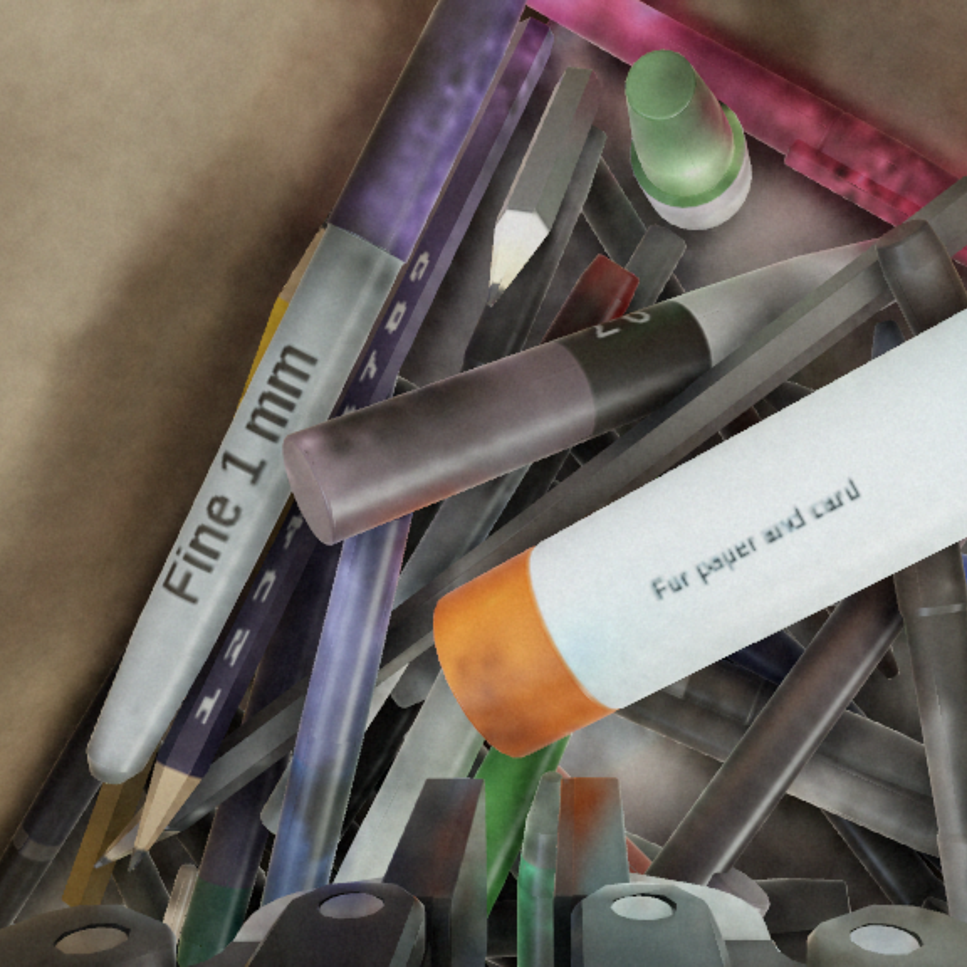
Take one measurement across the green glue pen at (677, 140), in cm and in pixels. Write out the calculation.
Real size ≈ 1.8 cm
Edge pixels: (629, 150), (741, 127)
Size in pixels = √((741 − 629)² + (150 − 127)²) = 114 px
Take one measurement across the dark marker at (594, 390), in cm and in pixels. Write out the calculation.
Real size ≈ 1.4 cm
Edge pixels: (574, 333), (609, 431)
Size in pixels = √((609 − 574)² + (431 − 333)²) = 104 px
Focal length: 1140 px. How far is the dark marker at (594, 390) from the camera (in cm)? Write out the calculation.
Distance = focal length × real size / size in pixels = 1140 × 1.4 / 104 = 15.3 cm
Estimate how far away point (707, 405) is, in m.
0.151
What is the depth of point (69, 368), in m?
0.150
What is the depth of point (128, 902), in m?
0.200
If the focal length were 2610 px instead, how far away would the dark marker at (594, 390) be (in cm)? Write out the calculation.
Distance = focal length × real size / size in pixels = 2610 × 1.4 / 104 = 35.1 cm
